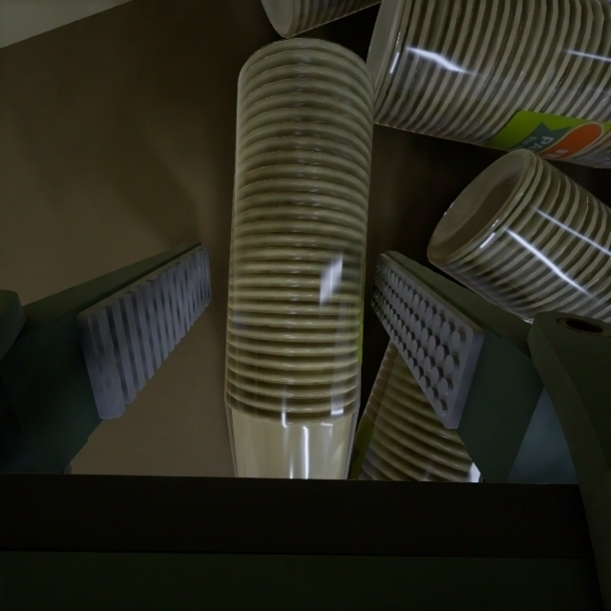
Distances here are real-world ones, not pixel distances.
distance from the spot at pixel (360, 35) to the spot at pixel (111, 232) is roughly 0.15 m
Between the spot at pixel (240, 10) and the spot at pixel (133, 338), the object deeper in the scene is the spot at pixel (240, 10).
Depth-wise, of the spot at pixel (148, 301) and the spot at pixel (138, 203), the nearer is the spot at pixel (148, 301).
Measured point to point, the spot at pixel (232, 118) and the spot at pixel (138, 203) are 0.06 m apart.
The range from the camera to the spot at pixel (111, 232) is 0.13 m.
